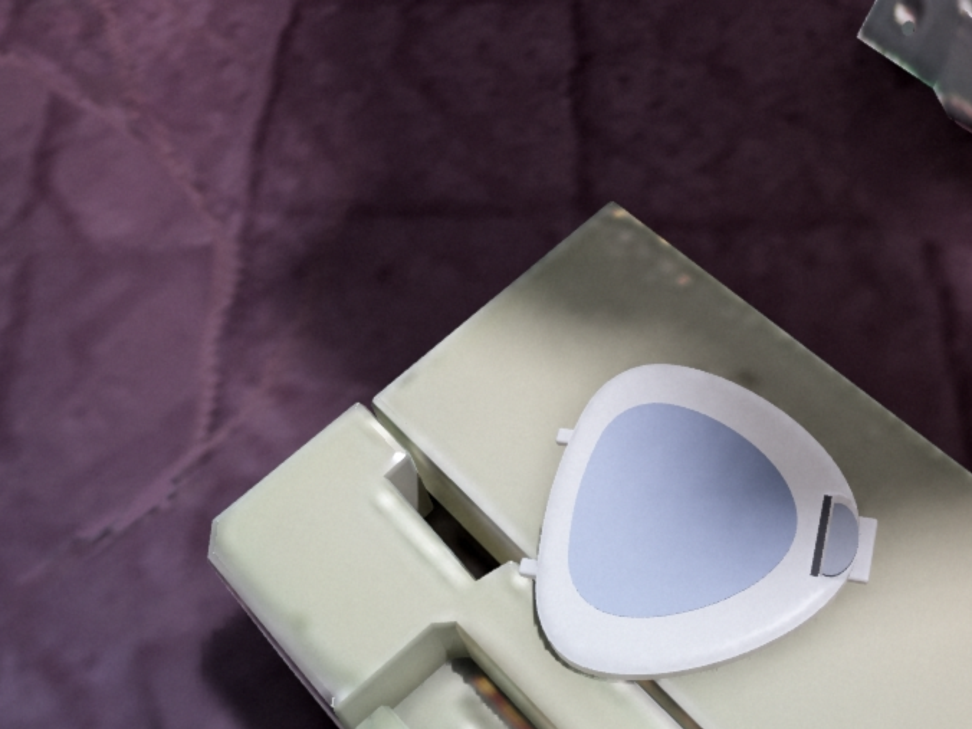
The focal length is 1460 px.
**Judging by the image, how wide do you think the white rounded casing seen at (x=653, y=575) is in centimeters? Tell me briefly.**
Best guess: 3.4 cm.

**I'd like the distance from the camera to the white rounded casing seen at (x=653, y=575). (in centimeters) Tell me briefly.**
Maybe 14.6 cm.

